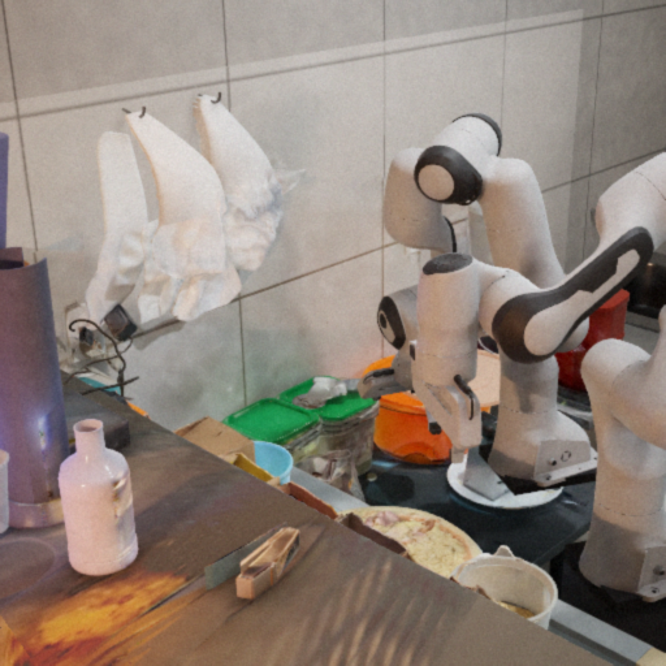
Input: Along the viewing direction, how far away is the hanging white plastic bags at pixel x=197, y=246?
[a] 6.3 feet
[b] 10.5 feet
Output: a
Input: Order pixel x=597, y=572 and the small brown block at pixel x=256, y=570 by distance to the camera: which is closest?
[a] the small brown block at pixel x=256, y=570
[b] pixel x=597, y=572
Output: a
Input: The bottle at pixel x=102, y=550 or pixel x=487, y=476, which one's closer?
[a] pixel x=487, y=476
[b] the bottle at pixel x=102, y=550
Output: b
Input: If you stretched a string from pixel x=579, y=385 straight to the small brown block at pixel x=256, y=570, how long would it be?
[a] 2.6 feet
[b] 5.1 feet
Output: b
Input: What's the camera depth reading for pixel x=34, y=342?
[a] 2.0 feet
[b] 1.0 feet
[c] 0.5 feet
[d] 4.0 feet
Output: d
